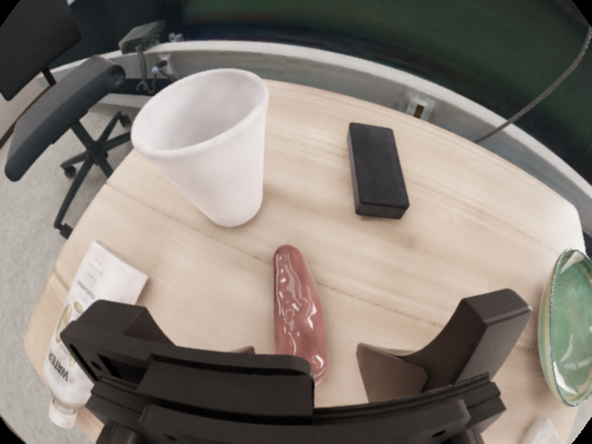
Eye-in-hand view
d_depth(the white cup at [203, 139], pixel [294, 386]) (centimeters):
19
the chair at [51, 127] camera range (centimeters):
40
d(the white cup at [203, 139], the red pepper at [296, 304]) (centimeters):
18
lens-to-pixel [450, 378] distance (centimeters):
5
